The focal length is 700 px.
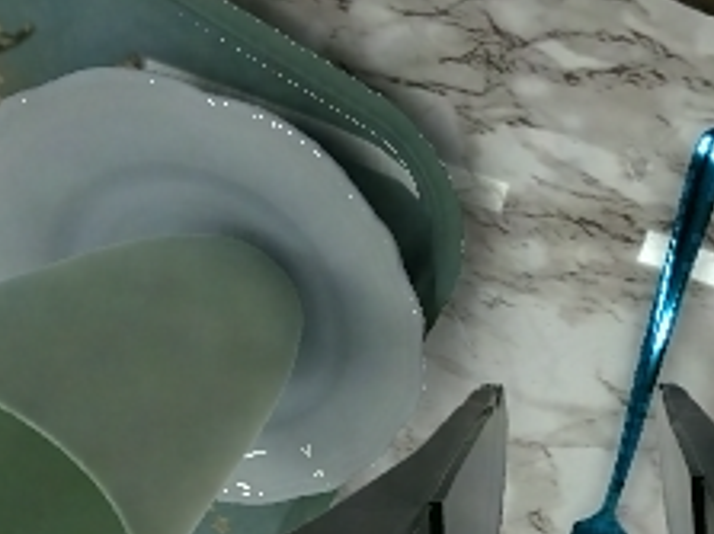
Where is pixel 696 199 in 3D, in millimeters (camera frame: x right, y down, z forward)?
(104, -22, 200)

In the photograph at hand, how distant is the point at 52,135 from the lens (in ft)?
0.814

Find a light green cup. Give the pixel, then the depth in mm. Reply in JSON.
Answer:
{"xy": [4, 391], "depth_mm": 156}

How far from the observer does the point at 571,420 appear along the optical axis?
0.823 feet

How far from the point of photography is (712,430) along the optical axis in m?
0.099

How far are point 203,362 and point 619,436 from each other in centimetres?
14.6

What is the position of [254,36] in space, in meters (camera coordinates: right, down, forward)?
(-0.021, -0.062, 0.223)

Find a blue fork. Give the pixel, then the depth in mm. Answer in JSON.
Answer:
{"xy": [705, 161], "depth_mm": 196}

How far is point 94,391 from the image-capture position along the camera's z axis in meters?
0.165

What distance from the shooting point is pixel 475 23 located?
21.4 centimetres

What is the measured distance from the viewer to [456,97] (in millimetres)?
224

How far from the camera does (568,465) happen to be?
25.9cm

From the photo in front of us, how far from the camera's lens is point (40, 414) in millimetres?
155
